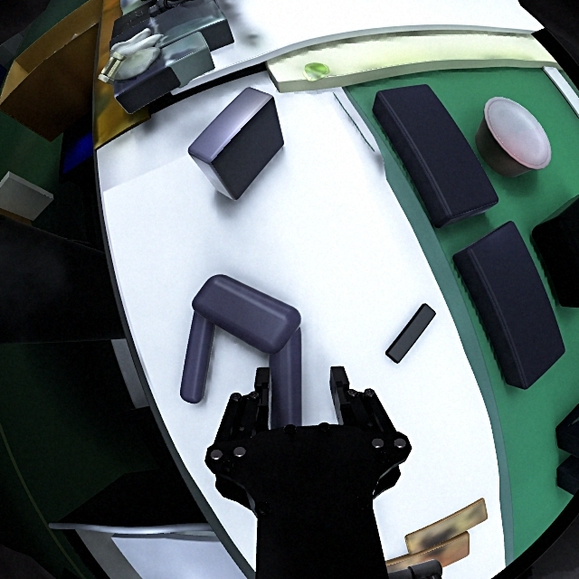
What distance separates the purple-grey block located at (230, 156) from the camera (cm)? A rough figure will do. Roughly 19 cm
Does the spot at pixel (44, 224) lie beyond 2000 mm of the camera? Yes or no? No
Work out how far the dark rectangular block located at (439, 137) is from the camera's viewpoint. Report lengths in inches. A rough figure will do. Roughly 8 in
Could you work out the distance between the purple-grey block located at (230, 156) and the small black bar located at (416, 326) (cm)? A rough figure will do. Roughly 19 cm
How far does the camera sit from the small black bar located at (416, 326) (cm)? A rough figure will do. Roughly 21 cm
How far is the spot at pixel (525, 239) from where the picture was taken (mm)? Roughly 224 mm
